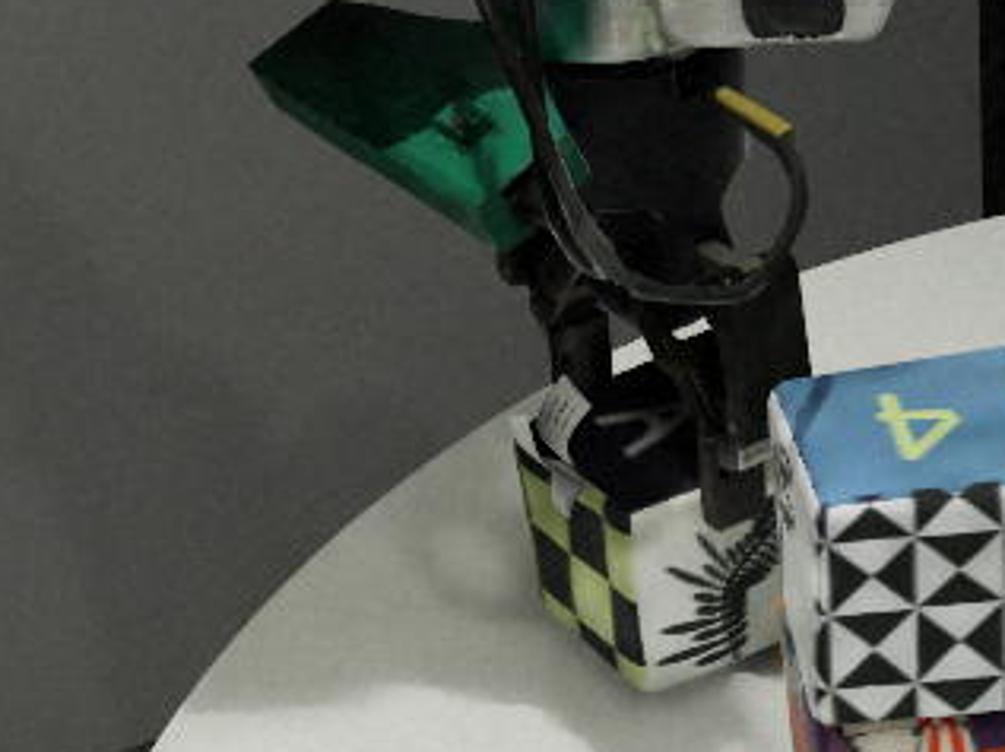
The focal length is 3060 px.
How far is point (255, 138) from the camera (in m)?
2.031
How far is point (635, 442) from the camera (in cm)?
102.2
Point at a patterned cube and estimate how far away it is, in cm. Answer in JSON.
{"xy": [943, 572], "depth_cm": 85.5}
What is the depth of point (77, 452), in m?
2.086
